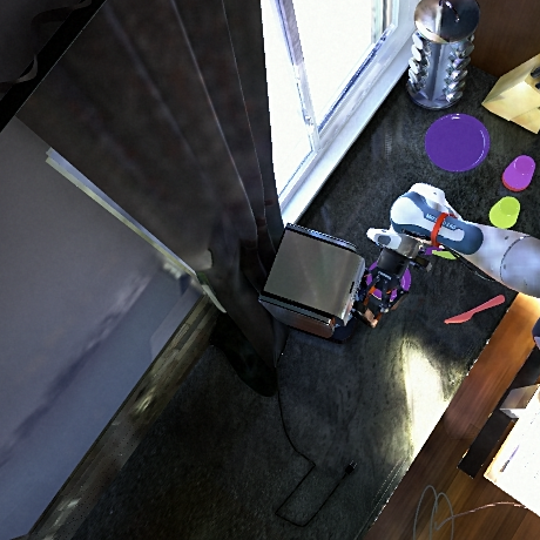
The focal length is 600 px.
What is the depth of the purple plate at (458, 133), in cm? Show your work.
Physical span ~ 18.3 cm
Opposite edges: (425, 142), (489, 142)
Span in the image = 489 - 425 = 64 px
Distance = focal length * physical span / span in the image = 600 * 18.3 / 64 = 171.6 cm
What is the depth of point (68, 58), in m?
0.650
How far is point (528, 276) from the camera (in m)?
1.107
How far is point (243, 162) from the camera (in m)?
1.179
